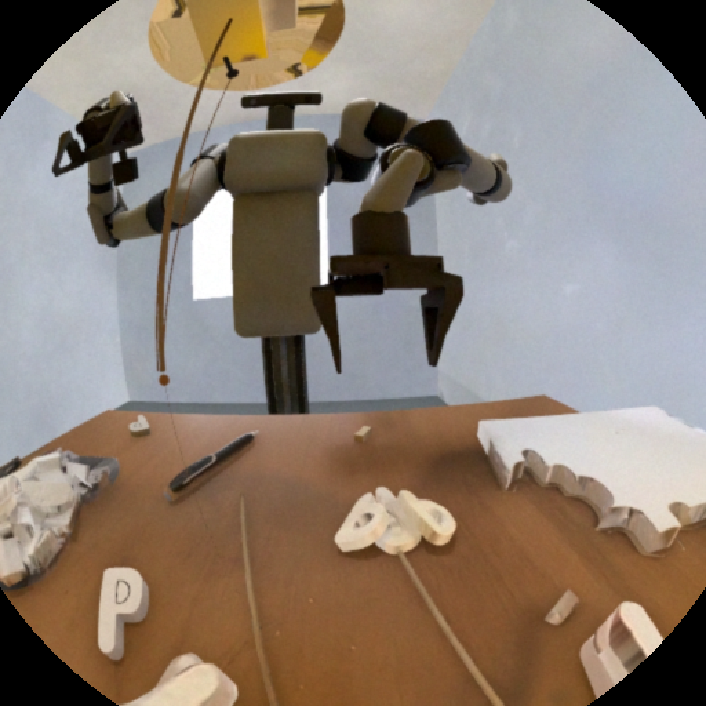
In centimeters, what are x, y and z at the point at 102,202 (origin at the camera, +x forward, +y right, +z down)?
(40.2, -53.8, -32.4)

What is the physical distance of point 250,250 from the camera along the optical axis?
486mm

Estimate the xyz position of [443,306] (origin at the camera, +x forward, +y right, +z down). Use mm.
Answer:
(249, 80, -41)

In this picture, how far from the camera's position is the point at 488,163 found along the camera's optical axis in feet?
1.042

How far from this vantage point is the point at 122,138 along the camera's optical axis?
25.0 cm

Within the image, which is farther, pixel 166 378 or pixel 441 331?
pixel 441 331

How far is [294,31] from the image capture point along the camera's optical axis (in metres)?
0.076

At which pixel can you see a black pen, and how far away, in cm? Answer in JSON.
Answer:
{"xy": [230, 450], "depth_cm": 26.5}

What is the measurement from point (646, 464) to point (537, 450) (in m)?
0.117

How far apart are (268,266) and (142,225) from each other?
11.22 inches

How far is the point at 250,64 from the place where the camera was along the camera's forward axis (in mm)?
94

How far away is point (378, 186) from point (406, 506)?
260mm

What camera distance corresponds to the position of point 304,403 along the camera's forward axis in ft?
2.197

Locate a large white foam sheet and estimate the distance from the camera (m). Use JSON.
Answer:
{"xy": [644, 497], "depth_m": 0.119}

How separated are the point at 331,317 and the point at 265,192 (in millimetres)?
386

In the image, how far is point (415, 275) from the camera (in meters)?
0.240

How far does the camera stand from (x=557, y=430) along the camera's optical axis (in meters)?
0.253

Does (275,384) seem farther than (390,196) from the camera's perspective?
Yes

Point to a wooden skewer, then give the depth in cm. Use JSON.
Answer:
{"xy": [247, 557], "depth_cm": 14.1}

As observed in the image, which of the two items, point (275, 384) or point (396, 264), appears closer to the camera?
point (396, 264)
